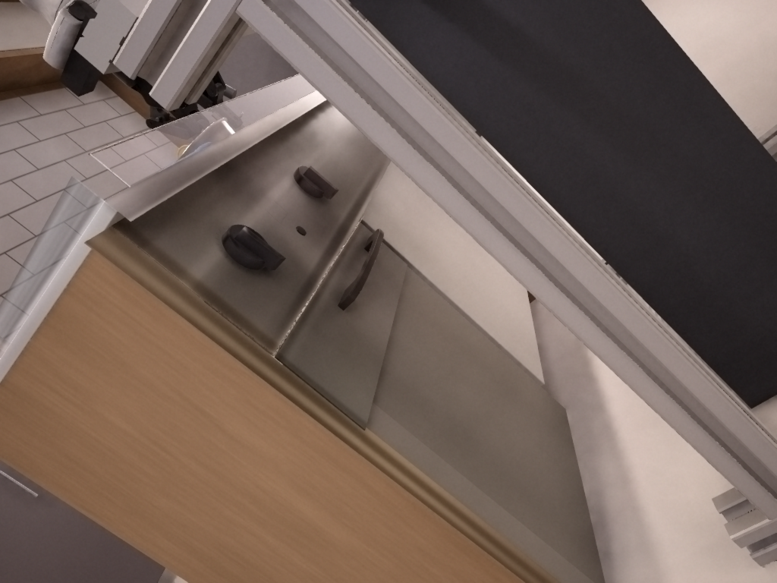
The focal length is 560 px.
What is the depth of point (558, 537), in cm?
51.3
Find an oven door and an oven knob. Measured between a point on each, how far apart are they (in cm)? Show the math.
Oven door: pixel (355, 322), depth ≈ 50.0 cm
Oven knob: pixel (312, 179), depth ≈ 61.0 cm
Offset across the image ≈ 16.0 cm
Depth offset = 61.0 - 50.0 = 11.0 cm
Total distance = √(offset across the image² + depth offset²) = √(16.0² + 11.0²) = 19.4 cm
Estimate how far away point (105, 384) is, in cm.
42.4
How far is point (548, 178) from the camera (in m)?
0.452
